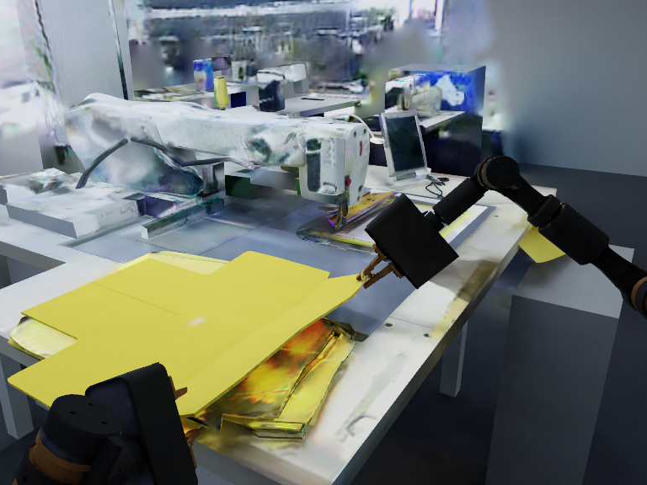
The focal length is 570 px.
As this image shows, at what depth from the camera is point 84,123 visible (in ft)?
5.67

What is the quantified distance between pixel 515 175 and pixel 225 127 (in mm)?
825

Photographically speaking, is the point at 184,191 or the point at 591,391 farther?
the point at 184,191

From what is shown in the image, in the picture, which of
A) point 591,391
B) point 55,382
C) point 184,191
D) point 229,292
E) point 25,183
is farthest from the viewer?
point 25,183

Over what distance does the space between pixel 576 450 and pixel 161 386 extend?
1326mm

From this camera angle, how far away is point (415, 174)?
1.98 metres

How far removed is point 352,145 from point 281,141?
184mm

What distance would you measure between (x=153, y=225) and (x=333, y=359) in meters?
0.75

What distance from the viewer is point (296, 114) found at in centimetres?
145.2

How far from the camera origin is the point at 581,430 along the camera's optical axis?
1.51 metres

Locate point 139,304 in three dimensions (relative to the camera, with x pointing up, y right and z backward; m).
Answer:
(-0.114, -0.339, -1.031)

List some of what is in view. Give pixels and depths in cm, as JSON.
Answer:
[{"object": "yellow sheet", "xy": [209, 351], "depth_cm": 88.4}, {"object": "display screen", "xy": [400, 137], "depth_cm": 192.0}]

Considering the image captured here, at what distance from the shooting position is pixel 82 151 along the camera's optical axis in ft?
5.79

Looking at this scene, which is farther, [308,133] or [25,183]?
[25,183]

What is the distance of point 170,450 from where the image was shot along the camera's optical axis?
0.56 metres

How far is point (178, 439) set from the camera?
1.909ft

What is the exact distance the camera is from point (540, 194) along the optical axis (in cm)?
93.8

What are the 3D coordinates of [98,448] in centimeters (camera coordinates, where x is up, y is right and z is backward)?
(-13.7, -15.0, -37.1)
